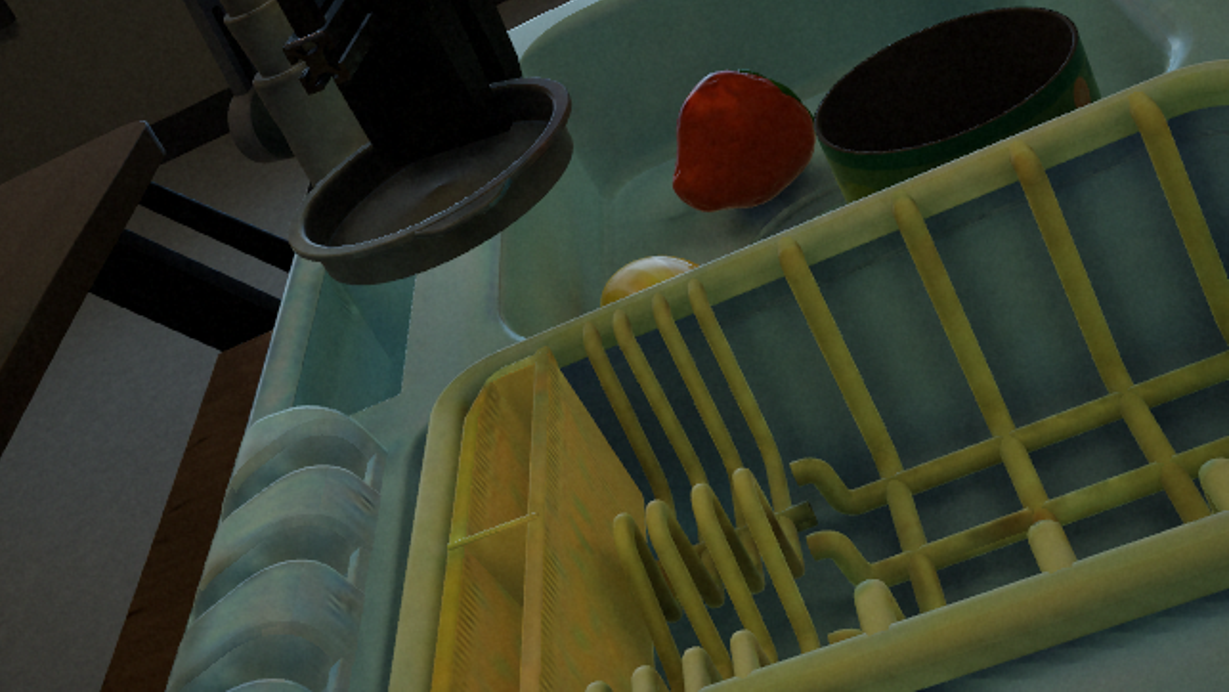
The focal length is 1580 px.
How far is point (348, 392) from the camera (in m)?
0.423
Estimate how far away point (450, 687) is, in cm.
25.5
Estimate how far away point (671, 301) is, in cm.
32.8
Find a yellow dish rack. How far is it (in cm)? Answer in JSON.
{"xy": [507, 448], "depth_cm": 32.7}
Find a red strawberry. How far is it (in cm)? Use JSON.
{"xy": [757, 148], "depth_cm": 46.6}
